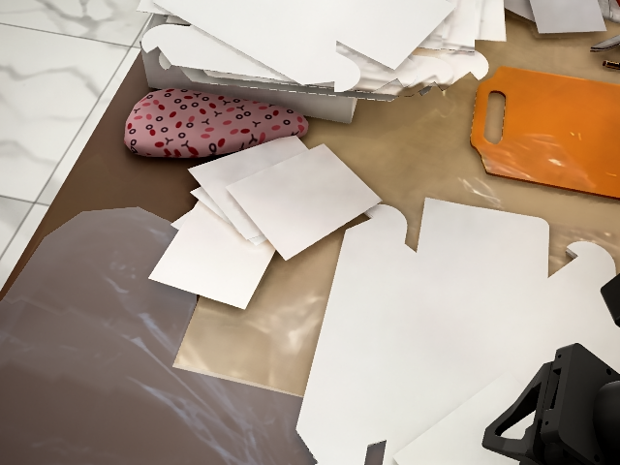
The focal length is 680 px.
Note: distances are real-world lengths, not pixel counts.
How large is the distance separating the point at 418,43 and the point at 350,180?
152 mm

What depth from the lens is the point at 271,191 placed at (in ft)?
2.103

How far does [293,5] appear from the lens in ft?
2.291

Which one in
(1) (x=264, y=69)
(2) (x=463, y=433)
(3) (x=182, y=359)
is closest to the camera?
(2) (x=463, y=433)

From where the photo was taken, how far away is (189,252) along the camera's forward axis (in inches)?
23.77

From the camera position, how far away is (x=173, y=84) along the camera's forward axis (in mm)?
734

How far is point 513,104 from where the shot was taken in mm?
741

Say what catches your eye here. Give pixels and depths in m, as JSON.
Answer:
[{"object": "white card", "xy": [302, 200], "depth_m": 0.639}, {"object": "orange cutting board", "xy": [560, 151], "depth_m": 0.700}, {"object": "white cutout", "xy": [426, 74], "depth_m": 0.656}]

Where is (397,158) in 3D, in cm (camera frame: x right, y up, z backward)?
(8.9, 7.5, -69.3)

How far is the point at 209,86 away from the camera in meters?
0.724

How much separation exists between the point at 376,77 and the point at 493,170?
0.150m

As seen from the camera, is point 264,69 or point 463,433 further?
point 264,69

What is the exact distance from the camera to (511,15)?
0.844 meters

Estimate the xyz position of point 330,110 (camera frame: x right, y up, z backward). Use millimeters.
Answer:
(22, 126, -711)

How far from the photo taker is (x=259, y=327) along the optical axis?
1.878 ft

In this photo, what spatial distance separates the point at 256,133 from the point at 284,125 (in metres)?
0.030

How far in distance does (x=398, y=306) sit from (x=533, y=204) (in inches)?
7.23

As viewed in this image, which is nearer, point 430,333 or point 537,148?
point 430,333
